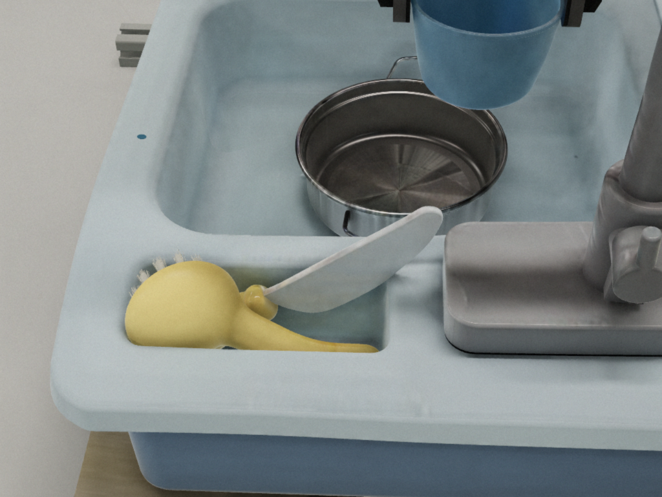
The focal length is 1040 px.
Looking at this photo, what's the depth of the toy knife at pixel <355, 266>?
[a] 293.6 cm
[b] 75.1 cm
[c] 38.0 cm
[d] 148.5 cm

[c]

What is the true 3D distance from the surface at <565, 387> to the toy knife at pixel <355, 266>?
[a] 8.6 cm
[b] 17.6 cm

[a]

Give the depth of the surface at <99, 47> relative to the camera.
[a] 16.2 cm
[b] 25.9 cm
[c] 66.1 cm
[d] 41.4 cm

[c]

